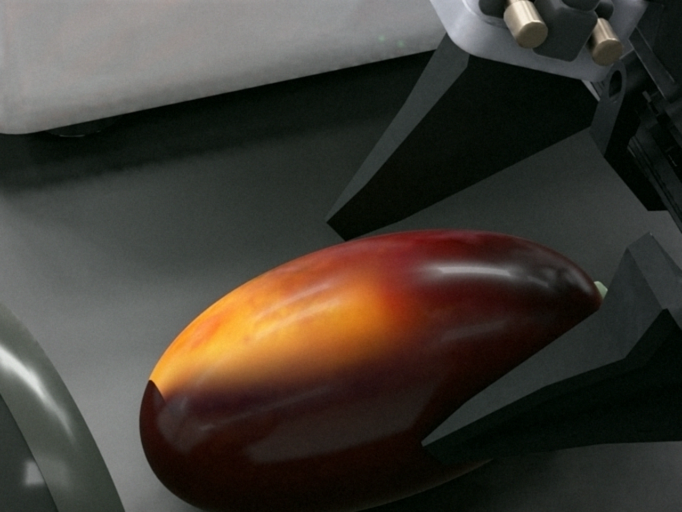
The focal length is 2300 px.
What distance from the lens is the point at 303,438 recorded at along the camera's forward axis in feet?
1.82

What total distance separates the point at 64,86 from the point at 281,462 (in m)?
0.17

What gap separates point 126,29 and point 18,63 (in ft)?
0.11

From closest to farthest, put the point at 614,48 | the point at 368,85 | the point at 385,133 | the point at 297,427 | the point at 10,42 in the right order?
1. the point at 614,48
2. the point at 297,427
3. the point at 385,133
4. the point at 10,42
5. the point at 368,85

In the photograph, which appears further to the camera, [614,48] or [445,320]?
[445,320]

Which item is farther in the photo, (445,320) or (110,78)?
(110,78)

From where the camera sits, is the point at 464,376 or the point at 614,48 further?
the point at 464,376

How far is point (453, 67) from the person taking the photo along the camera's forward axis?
0.61 meters

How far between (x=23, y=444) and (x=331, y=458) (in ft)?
0.51

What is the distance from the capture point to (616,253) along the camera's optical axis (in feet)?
2.18

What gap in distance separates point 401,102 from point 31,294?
13.6 centimetres

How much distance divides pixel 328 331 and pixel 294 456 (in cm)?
3.1

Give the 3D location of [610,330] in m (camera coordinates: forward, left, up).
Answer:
(0.529, -0.062, -0.017)

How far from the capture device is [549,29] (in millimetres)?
490

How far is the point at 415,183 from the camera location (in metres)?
0.62

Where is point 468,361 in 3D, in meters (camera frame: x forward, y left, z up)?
(0.562, -0.031, -0.026)

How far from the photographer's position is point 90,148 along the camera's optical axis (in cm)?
71.2

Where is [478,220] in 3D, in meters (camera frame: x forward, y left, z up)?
(0.677, -0.040, 0.010)

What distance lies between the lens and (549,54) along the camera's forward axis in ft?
1.62

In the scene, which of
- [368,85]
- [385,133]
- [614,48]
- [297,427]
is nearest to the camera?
[614,48]

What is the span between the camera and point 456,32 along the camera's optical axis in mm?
509

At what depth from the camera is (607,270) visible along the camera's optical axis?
658mm

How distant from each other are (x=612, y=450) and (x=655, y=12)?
0.447 feet
